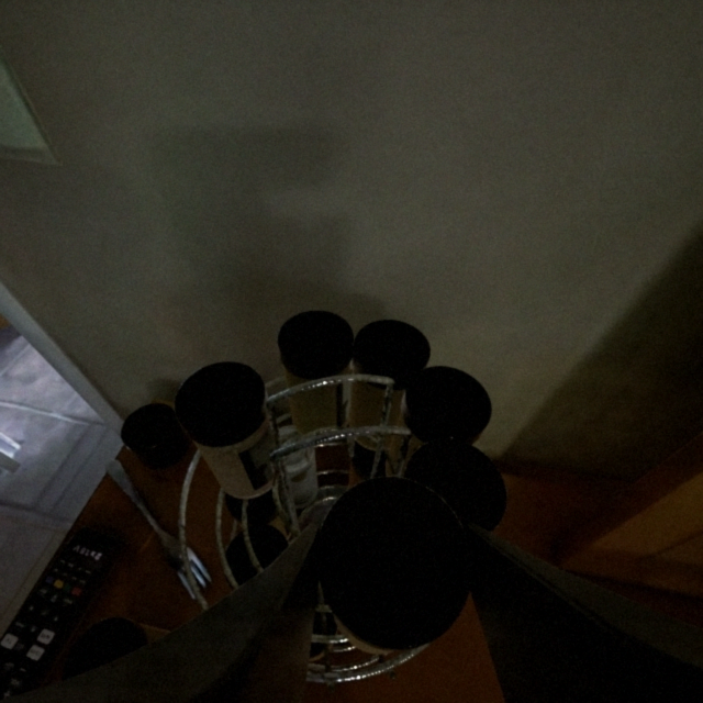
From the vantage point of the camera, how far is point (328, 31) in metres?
0.18

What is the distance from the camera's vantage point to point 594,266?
24.3 cm

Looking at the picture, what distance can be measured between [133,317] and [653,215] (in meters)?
0.43

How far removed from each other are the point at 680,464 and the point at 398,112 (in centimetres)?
26.9

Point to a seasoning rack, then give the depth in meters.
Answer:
(328, 498), 0.343 meters

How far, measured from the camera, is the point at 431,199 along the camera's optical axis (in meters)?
0.23

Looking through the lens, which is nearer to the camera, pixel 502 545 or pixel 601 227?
pixel 502 545

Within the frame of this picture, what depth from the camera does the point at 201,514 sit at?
0.38 meters

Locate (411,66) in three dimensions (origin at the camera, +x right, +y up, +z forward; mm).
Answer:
(29, 138, 182)

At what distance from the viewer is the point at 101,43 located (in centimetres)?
20.1

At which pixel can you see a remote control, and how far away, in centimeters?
[51,617], 29.8 centimeters

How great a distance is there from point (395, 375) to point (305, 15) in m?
0.18

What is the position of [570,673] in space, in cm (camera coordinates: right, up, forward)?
(3.6, -5.3, 6.1)

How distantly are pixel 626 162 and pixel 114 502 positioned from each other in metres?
0.50

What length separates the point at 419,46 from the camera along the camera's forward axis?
17.6cm

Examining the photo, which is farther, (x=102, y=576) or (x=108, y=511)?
(x=108, y=511)

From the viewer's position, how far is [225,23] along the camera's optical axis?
184 mm

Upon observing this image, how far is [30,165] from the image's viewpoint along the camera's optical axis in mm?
268
